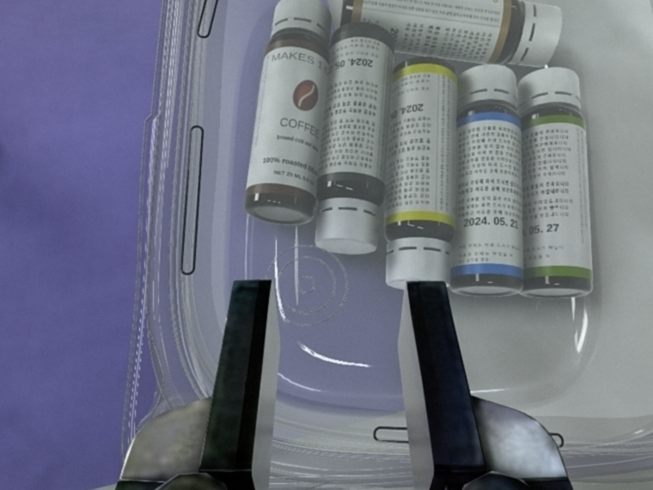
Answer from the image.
Between the spot at <140, 73> and the spot at <9, 441>, the greater distance from the camera belongs to the spot at <140, 73>.
The spot at <127, 361> is at a depth of 18 cm.
The spot at <74, 334> lies at roughly 18 cm from the camera.
In this image, the depth of the spot at <14, 327> is roughly 18 cm.
Relative to the camera, the spot at <31, 89> sits at a depth of 21 cm.
